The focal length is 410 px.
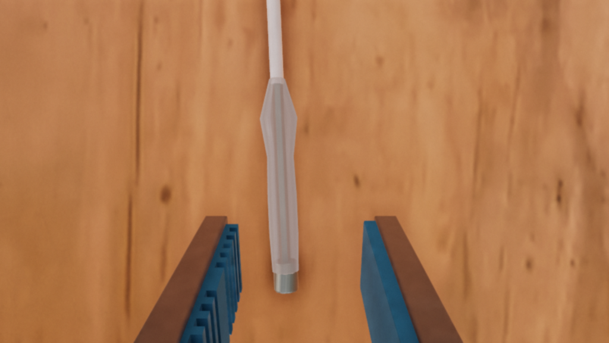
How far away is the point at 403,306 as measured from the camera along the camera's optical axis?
0.074m

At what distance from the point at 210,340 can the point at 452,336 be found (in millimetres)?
43

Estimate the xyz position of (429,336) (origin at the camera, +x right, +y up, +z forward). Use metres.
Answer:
(0.020, -0.027, 0.066)

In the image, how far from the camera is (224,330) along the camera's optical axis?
88mm

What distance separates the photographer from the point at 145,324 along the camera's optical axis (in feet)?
0.227

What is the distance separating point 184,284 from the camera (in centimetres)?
8.0

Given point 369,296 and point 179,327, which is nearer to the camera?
point 179,327

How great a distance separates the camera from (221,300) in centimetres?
8.5

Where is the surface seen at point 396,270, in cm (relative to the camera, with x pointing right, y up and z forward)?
(1.9, -2.0, 8.4)

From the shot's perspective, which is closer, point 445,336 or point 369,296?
point 445,336

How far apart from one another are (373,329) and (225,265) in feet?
0.120

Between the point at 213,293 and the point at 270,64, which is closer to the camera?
the point at 213,293

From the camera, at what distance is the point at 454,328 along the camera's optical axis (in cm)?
6.8

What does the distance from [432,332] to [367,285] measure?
0.110 feet

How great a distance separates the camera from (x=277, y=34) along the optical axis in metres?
0.143

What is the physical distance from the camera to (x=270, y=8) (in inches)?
5.59

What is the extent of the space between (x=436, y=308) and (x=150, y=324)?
50 mm
